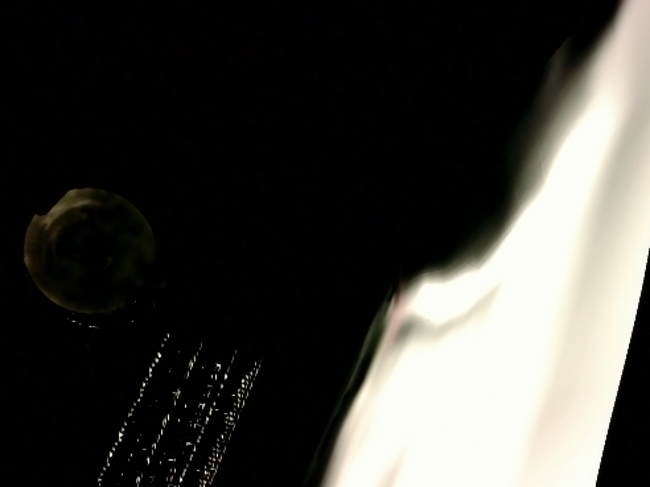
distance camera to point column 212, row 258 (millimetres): 1170
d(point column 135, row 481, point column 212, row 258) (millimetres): 331
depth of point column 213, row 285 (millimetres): 1157
